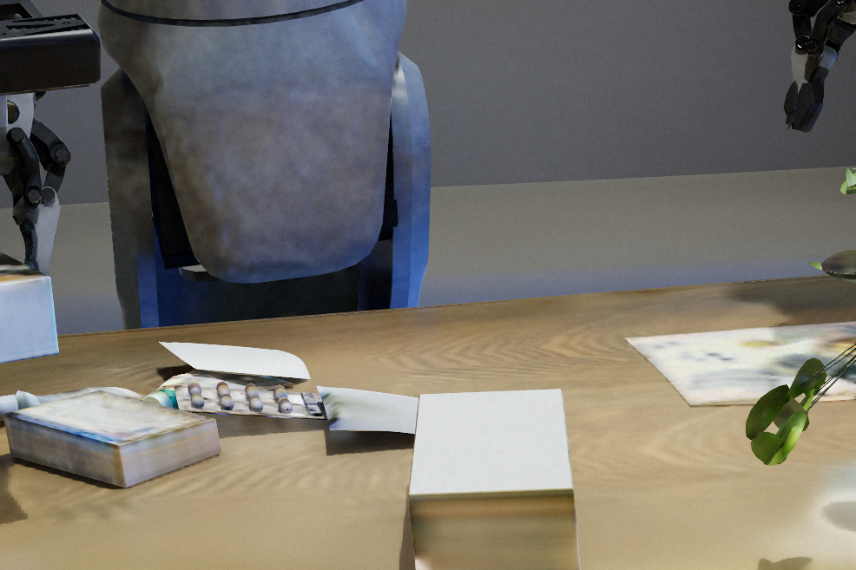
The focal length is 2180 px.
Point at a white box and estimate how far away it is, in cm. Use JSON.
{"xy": [474, 530], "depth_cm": 100.1}
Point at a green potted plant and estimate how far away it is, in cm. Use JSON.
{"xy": [792, 422], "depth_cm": 98.1}
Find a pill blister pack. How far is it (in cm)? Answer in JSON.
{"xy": [224, 405], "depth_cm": 127.2}
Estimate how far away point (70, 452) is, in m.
1.215
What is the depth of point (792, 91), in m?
1.314
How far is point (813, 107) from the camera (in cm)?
131.6
